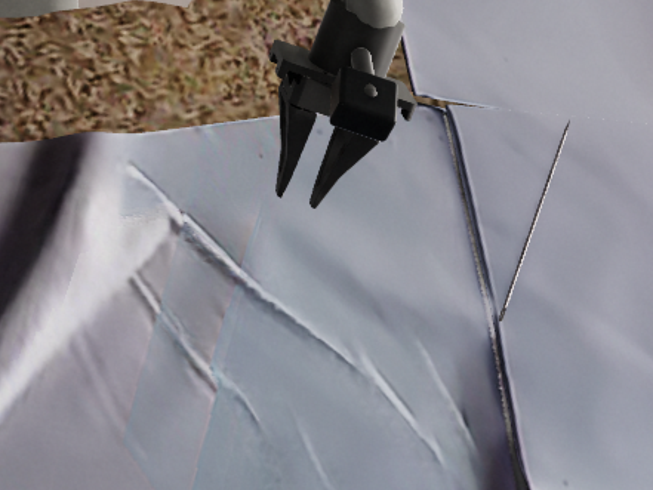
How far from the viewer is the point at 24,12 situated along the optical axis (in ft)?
7.967

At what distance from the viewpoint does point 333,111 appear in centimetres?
139.4

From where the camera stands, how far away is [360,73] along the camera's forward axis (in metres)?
1.413

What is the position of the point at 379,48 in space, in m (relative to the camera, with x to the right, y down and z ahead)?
(0.037, -0.137, 1.463)

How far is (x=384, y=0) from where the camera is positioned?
1445 mm

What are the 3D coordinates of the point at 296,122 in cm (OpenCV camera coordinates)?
(-2.1, -8.6, 146.7)

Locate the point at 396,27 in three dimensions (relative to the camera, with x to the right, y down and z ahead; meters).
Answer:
(0.048, -0.152, 1.464)

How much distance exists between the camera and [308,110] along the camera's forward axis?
1.469m

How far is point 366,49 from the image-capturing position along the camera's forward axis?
145.7 centimetres

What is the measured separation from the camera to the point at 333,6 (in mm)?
1467

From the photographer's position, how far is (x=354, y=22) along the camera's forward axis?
1.456 meters

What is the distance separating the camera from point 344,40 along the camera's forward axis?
1.460 meters
